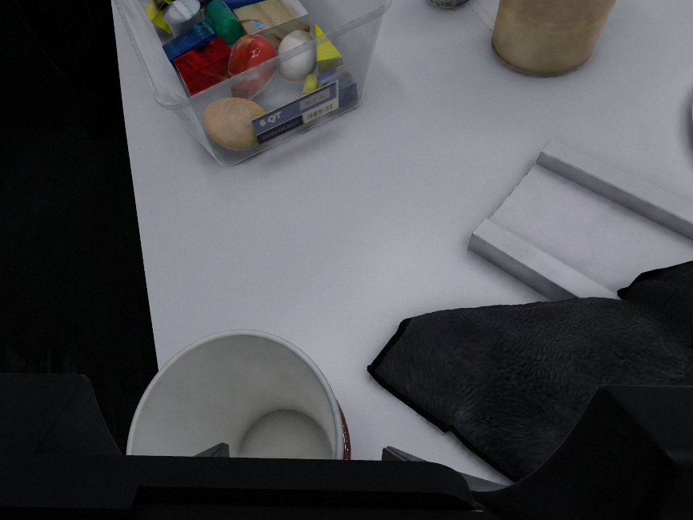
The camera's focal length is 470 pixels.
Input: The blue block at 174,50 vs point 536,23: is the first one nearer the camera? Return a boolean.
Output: false
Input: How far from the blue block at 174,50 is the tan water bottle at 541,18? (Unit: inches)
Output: Best guess: 13.7 in.
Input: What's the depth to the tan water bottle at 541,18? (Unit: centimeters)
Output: It's roughly 39.9 cm from the lens.
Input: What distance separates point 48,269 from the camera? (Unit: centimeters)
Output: That's 127.8 cm.
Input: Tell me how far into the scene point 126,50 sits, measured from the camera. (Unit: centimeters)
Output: The depth is 52.5 cm.
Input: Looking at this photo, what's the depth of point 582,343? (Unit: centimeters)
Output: It's roughly 31.4 cm from the lens.
